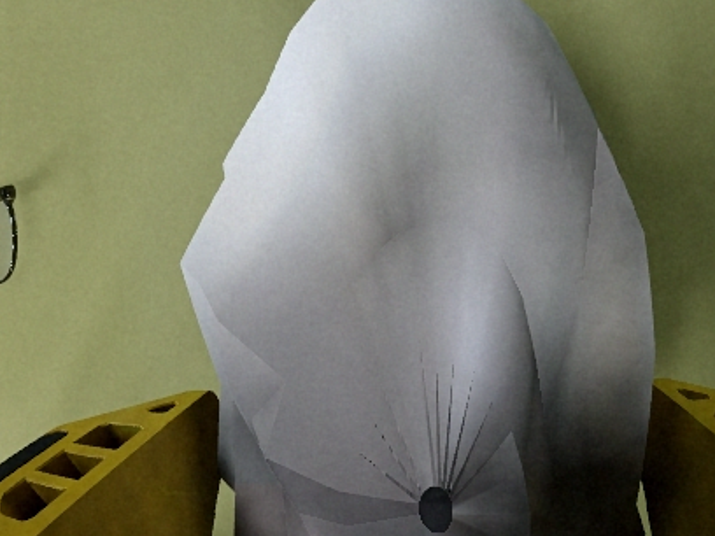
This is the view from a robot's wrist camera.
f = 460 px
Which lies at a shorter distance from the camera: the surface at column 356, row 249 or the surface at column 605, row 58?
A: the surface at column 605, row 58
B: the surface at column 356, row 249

B

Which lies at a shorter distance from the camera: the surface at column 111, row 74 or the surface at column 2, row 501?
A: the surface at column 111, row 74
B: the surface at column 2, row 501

B

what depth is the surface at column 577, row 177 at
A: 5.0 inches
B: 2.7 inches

B

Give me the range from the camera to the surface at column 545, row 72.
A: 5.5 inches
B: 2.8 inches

B

